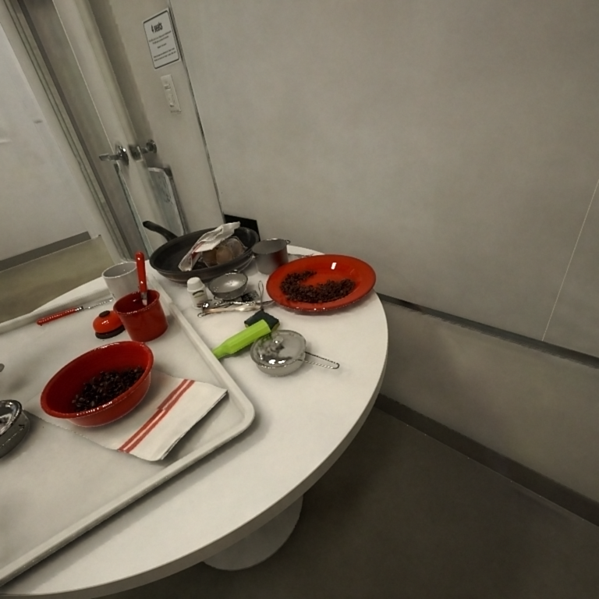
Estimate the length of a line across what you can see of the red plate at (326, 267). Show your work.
Actual span ≈ 25.4 cm
Opposite edges: (266, 287), (375, 277)
Apparent span = √((375 − 266)² + (287 − 277)²) = 109 px
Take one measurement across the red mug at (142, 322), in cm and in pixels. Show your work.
Actual span ≈ 11.2 cm
Opposite edges: (133, 292), (148, 341)
Apparent span = √((148 − 133)² + (341 − 292)²) = 51 px
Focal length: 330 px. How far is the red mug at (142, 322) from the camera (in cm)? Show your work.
Distance = focal length × actual span / apparent span = 330 × 11.2 / 51 = 72.5 cm
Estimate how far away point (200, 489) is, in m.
0.414
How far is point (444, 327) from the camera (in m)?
0.941
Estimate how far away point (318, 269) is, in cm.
86.0
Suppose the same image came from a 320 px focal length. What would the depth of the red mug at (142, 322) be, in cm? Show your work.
Distance = focal length × actual span / apparent span = 320 × 11.2 / 51 = 70.3 cm
